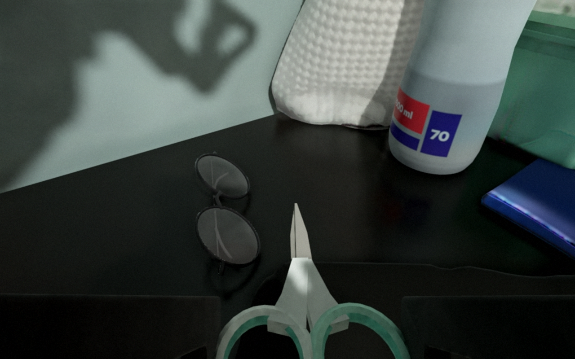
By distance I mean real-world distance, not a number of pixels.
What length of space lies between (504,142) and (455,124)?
0.120 metres

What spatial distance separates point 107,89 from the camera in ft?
0.984

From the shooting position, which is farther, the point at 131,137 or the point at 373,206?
the point at 131,137

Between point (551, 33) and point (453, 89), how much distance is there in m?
0.107

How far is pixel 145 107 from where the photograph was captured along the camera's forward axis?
1.075 ft

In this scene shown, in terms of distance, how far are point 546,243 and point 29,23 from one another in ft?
1.372

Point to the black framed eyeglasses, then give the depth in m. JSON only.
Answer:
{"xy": [240, 244], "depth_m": 0.226}

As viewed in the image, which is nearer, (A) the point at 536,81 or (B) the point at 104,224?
(B) the point at 104,224

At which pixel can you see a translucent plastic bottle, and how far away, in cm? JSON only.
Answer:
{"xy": [457, 59], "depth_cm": 24.7}

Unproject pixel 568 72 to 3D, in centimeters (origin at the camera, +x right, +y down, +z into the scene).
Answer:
(23.7, -9.1, 27.9)

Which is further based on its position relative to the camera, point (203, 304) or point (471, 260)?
point (471, 260)

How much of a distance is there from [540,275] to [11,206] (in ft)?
1.319

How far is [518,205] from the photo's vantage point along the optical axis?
0.267 m

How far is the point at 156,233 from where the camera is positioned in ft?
0.819

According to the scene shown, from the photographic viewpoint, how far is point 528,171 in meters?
0.306

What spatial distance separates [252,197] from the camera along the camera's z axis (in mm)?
283

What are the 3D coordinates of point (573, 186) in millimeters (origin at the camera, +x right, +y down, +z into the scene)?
(245, 6, 284)

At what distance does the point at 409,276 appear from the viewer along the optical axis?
0.683ft

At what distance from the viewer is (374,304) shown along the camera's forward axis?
0.188 meters
